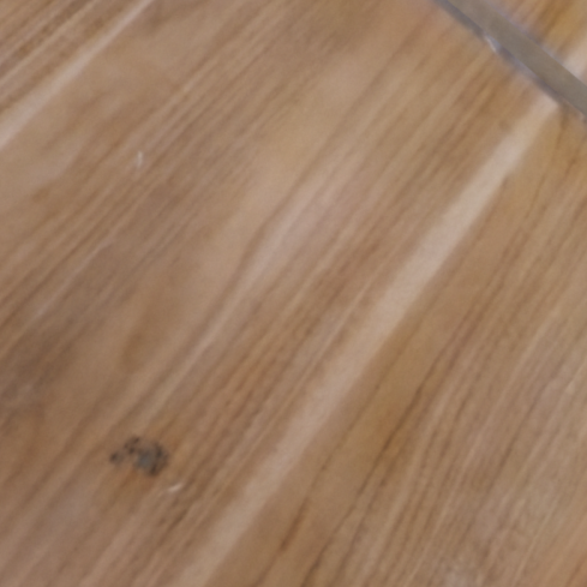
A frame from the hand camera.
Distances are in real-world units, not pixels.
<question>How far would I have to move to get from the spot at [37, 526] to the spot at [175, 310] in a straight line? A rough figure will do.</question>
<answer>around 10 cm</answer>
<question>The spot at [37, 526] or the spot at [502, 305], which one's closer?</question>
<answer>the spot at [37, 526]</answer>
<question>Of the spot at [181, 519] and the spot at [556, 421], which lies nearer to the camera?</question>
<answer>the spot at [181, 519]</answer>
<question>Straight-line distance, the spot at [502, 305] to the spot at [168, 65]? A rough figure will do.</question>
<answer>around 18 cm</answer>
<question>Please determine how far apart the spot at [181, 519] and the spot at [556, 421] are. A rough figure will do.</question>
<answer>around 17 cm</answer>
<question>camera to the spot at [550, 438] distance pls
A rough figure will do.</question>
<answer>around 46 cm</answer>
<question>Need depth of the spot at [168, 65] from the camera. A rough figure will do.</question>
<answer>around 45 cm</answer>
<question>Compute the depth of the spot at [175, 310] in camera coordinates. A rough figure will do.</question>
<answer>around 42 cm</answer>
